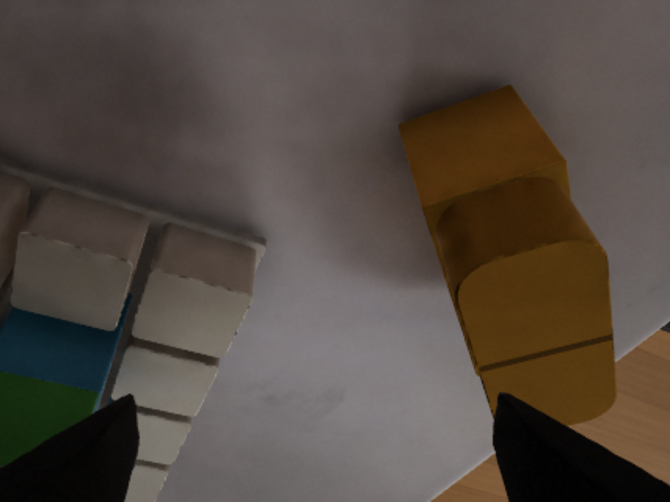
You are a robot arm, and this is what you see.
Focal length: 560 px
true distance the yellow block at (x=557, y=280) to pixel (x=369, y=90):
6.6cm
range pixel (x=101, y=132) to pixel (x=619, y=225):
15.0cm
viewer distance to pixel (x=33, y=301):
14.6cm
